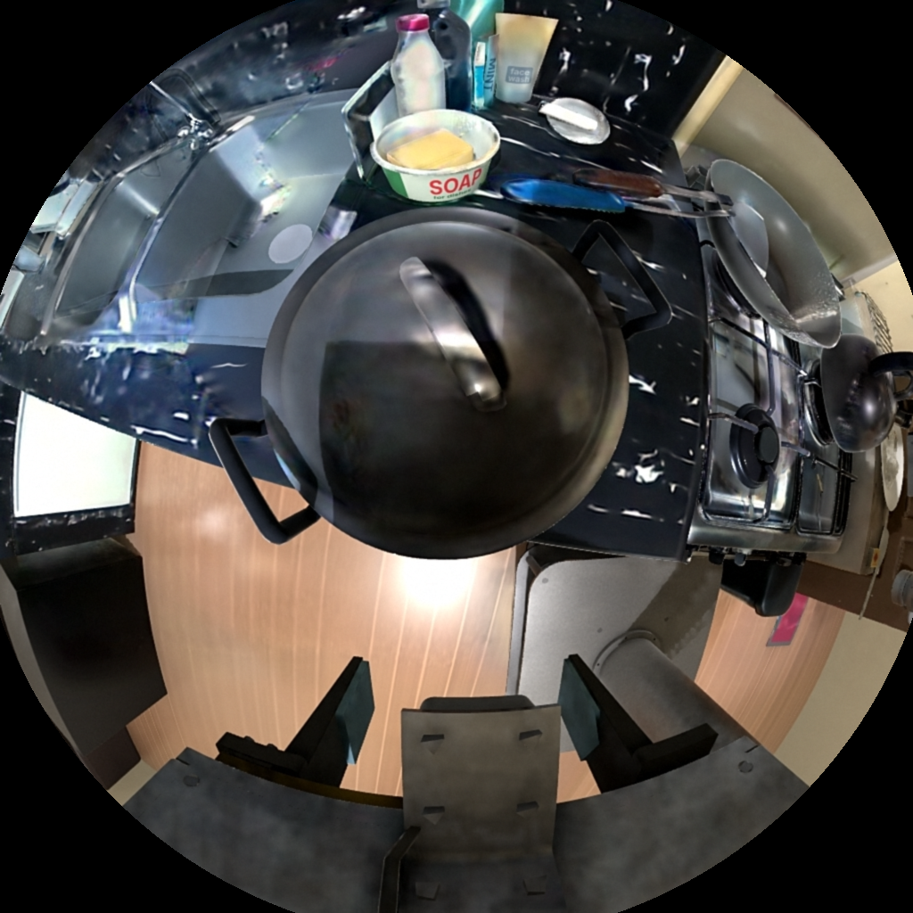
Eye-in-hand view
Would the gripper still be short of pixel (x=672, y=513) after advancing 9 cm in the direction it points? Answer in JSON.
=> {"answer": true}
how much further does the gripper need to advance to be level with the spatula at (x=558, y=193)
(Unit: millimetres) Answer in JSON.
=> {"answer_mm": 110}
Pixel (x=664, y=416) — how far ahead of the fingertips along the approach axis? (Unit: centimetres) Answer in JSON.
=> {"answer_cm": 12.8}
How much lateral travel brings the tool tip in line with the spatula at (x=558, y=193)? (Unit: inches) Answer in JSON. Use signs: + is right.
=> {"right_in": 3.8}
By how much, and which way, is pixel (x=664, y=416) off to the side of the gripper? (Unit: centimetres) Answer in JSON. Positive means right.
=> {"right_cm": 17.9}
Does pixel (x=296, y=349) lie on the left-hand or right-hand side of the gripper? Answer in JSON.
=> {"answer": "left"}
